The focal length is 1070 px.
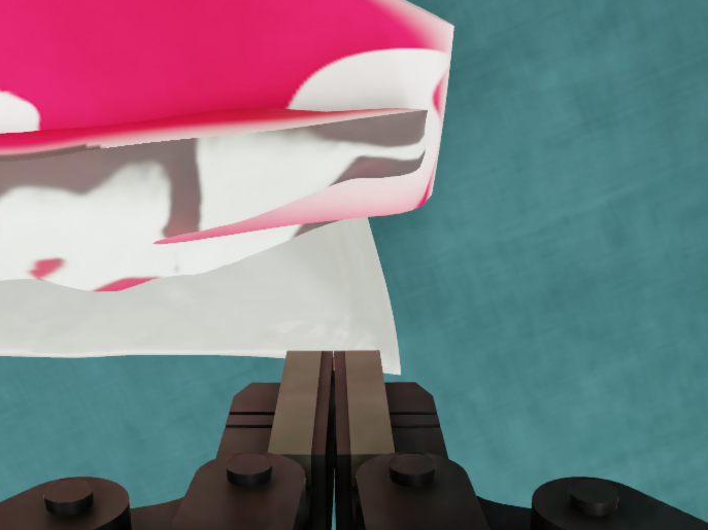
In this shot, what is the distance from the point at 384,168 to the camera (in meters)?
0.190

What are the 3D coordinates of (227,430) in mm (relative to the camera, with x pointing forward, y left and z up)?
(136, 16, -21)

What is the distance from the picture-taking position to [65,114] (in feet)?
0.565

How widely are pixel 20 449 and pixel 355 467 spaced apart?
210 millimetres

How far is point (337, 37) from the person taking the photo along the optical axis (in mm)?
181

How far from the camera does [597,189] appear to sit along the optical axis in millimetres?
284

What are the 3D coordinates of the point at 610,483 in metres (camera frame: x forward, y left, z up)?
(0.112, -0.027, -0.023)

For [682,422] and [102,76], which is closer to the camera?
[102,76]

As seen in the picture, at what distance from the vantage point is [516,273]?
29.1cm

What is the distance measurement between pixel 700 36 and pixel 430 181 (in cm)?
11.2

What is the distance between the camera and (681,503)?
0.311m

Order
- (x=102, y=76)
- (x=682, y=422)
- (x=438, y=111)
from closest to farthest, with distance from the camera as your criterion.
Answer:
(x=102, y=76), (x=438, y=111), (x=682, y=422)

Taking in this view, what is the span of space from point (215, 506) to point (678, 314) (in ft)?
0.702

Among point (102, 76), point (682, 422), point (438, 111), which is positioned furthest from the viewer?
point (682, 422)

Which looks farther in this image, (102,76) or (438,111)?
(438,111)

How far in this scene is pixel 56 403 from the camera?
11.84 inches

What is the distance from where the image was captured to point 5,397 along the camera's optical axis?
0.300 meters

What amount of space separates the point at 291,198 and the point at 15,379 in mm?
146

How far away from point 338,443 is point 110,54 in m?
0.079

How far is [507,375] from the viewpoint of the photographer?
11.77 inches

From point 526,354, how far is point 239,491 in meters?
0.197

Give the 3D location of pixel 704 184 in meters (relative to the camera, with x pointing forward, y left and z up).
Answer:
(0.284, -0.092, 0.021)
